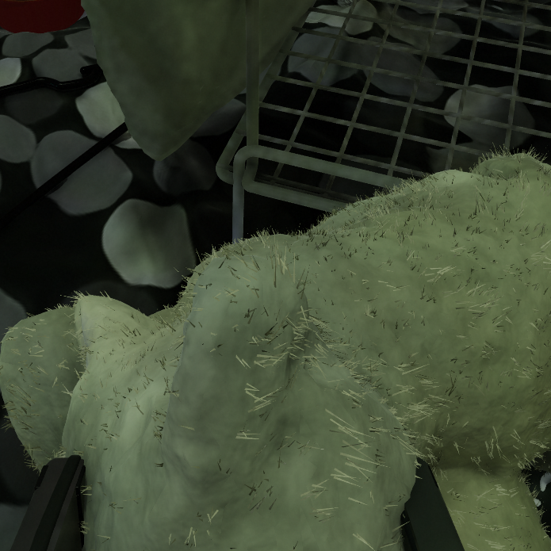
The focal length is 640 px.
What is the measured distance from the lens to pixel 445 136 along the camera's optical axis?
0.59 m

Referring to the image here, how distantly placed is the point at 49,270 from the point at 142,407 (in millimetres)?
382

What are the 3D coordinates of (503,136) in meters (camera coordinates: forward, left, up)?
(0.584, -0.202, 0.123)

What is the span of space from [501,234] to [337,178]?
1.270ft

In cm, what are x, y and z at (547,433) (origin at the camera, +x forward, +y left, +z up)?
(14.5, -5.9, -3.4)

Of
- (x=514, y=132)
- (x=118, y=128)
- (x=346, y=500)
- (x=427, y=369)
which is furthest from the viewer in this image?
(x=514, y=132)

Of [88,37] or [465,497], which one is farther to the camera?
[88,37]

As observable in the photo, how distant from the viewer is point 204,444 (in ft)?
0.24

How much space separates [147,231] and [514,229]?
1.227ft

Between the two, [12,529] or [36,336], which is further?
[12,529]

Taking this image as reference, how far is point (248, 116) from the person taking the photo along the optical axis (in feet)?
0.97

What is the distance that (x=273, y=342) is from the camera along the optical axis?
7.9cm

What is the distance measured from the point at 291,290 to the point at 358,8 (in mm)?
644

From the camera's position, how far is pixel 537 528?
0.14 metres

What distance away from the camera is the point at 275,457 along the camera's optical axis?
8.0 centimetres

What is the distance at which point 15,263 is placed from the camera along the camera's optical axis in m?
0.44

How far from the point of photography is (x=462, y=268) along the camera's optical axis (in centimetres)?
13.1
